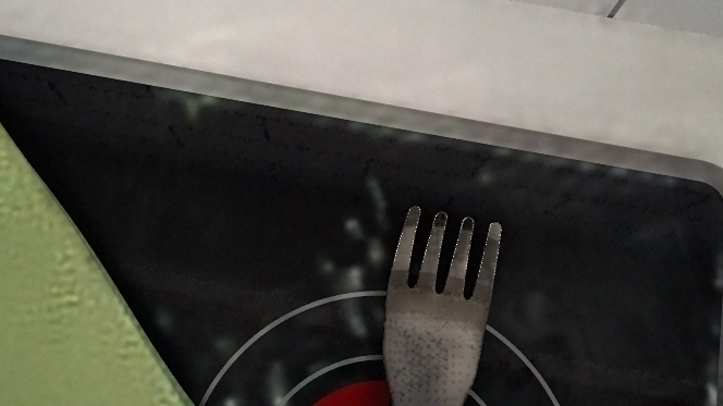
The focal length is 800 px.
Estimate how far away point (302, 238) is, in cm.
19.3
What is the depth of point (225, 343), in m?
0.186
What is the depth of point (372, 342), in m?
0.187
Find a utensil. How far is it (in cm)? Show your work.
Position in the image: (424, 366)
Edges: (385, 302), (487, 319)
Apparent size = √((487 − 385)² + (319 − 302)²) = 103 px
True size ≈ 2.4 cm
Distance = focal length × true size ÷ apparent size = 800 × 2.4 ÷ 103 = 18.6 cm
